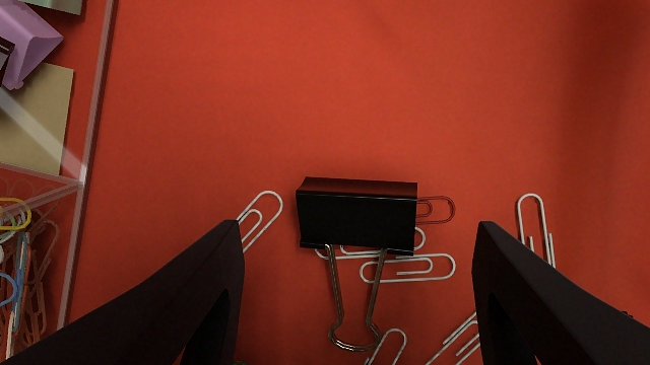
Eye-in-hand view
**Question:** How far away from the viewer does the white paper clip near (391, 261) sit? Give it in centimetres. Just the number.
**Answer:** 15.8

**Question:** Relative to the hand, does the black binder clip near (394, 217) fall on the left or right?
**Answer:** right

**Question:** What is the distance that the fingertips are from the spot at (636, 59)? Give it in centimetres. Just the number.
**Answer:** 8.5

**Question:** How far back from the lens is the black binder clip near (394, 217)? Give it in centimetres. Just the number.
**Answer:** 14.3

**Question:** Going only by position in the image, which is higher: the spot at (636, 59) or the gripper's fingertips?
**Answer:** the spot at (636, 59)

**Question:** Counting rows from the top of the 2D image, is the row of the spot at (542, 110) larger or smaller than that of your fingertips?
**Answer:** smaller

